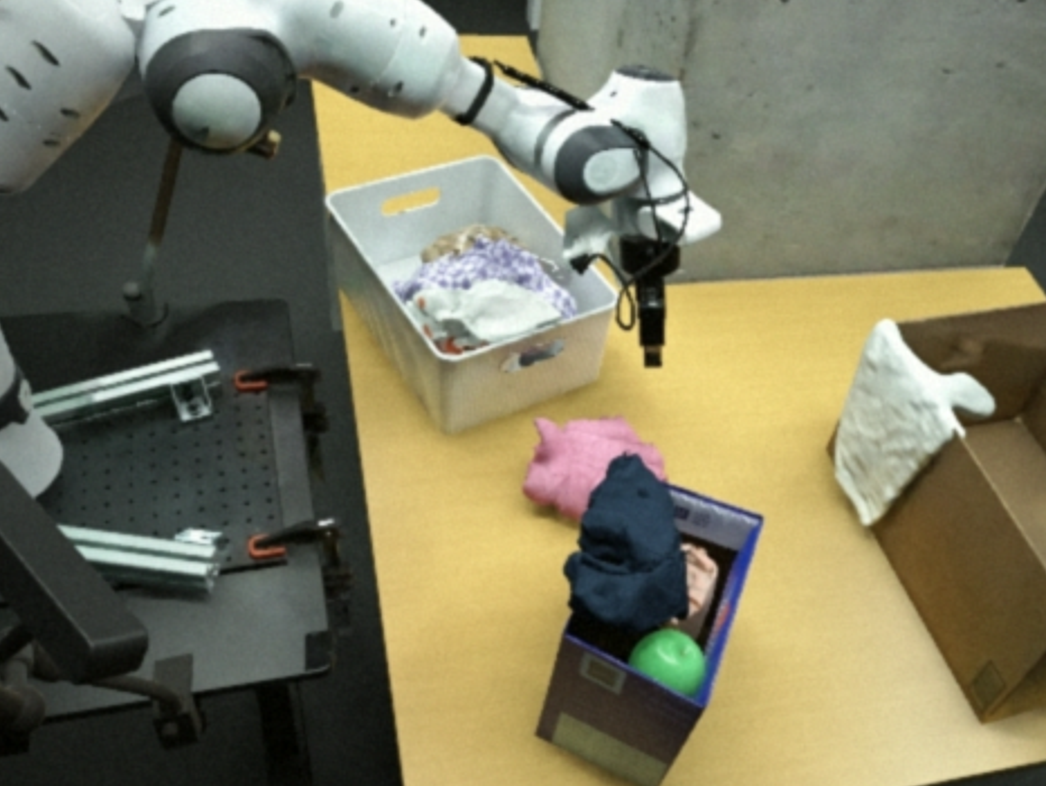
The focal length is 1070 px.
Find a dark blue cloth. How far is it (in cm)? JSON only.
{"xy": [613, 598], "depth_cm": 105.6}
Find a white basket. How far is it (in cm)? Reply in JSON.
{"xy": [373, 254], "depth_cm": 169.3}
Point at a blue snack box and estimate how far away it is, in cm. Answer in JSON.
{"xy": [636, 708], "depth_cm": 111.2}
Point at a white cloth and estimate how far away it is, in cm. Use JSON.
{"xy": [892, 380], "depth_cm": 139.0}
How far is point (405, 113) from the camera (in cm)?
101.1
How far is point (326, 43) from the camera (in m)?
0.93
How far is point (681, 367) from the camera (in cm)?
168.9
